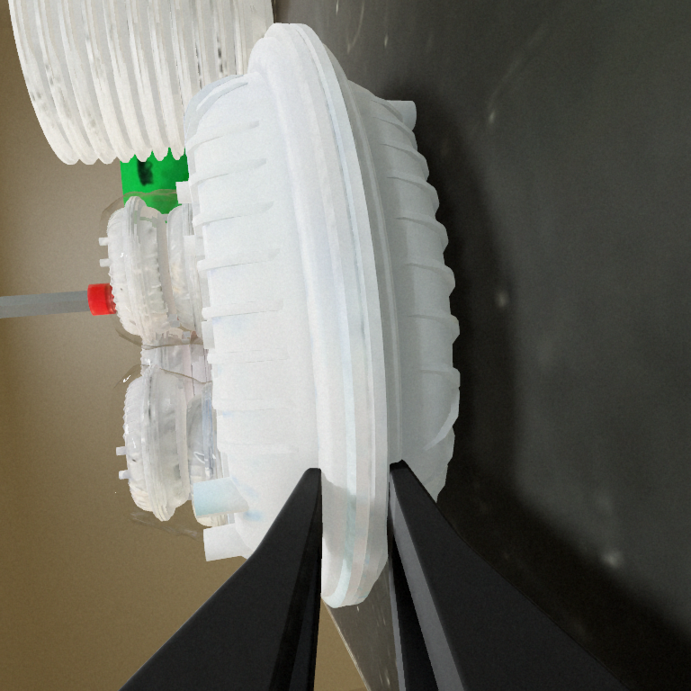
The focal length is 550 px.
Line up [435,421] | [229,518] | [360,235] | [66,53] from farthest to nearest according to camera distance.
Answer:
[66,53] > [229,518] > [435,421] > [360,235]

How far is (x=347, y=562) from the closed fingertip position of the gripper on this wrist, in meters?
0.02

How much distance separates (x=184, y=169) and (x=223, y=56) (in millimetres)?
395

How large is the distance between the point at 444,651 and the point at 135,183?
799 mm

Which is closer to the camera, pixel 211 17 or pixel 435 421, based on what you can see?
pixel 435 421

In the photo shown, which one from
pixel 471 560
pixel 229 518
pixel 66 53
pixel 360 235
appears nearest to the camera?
pixel 471 560

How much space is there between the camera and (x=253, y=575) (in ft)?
0.24

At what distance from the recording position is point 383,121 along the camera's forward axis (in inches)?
4.95

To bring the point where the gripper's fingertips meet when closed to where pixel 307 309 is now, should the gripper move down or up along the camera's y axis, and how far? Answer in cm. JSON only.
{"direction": "up", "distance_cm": 3.7}

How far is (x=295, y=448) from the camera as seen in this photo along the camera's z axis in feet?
0.36

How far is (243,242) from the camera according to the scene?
107 millimetres

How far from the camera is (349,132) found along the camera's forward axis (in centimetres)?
10.2

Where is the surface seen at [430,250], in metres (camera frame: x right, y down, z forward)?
(0.018, -0.020, 0.116)

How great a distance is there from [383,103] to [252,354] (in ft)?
0.24

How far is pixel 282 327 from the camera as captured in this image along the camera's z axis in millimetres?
105

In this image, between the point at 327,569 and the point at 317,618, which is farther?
the point at 327,569

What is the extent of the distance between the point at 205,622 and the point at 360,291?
0.06m

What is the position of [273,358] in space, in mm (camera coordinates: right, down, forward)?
(-14, 3, 105)

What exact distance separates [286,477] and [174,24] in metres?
0.39

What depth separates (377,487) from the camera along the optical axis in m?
0.10

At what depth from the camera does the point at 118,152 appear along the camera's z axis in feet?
1.47

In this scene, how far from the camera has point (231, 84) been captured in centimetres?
13.3

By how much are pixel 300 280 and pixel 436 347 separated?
0.106 feet

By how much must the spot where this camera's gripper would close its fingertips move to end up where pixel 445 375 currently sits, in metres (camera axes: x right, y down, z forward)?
(0.020, -0.023, 0.002)

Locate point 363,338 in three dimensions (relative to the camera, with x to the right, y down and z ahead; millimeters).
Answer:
(3, -1, 97)

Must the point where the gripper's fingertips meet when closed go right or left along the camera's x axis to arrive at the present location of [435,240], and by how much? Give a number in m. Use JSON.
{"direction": "right", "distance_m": 0.017}
